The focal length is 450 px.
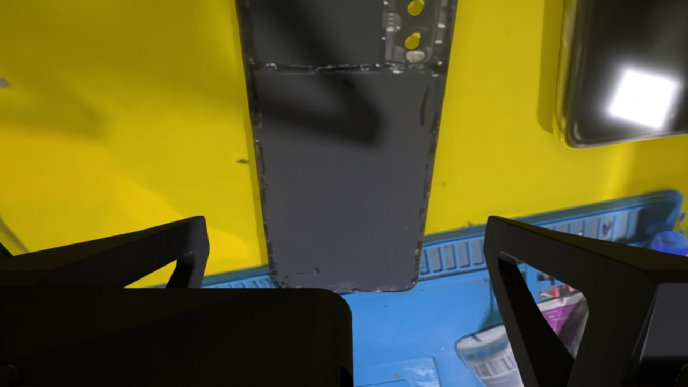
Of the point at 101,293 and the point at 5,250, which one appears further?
the point at 5,250

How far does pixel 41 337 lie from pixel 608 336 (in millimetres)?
99

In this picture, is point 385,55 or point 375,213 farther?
point 375,213

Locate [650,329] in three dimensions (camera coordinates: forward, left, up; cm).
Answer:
(7.9, -5.4, -2.4)

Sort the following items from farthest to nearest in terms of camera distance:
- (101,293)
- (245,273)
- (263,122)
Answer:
(245,273), (263,122), (101,293)

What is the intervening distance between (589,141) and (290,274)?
144mm

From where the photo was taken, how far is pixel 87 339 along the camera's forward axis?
0.218ft

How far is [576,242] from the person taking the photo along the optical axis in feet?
0.335

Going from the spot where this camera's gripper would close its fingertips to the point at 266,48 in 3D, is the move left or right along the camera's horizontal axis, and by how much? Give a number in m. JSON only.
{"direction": "left", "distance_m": 0.028}

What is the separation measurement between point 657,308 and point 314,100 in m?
0.125

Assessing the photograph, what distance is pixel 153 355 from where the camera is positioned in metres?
0.063

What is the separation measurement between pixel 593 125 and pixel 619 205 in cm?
5.4

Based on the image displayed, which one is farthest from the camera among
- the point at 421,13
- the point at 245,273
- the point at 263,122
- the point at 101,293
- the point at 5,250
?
the point at 5,250

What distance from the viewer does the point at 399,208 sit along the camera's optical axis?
198mm

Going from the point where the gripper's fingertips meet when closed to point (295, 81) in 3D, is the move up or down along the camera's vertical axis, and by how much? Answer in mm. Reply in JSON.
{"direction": "up", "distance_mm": 55}

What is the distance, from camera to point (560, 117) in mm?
168

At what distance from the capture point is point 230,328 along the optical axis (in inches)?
2.61

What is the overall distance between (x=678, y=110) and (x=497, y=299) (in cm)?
10.1

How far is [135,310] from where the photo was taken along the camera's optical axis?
7.0 centimetres

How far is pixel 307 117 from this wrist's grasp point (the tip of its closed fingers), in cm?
4.9

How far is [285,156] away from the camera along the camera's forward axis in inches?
7.18

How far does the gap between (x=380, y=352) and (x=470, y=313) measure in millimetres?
60

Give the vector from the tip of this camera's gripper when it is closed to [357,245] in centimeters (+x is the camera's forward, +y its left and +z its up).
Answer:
(5.7, -0.6, -1.1)

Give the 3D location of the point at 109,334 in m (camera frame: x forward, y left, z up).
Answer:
(0.067, 0.035, -0.021)

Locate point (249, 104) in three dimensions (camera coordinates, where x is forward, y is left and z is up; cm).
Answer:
(16.9, 3.6, 3.4)

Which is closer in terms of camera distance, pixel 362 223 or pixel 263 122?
pixel 263 122

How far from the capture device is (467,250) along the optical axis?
0.707ft
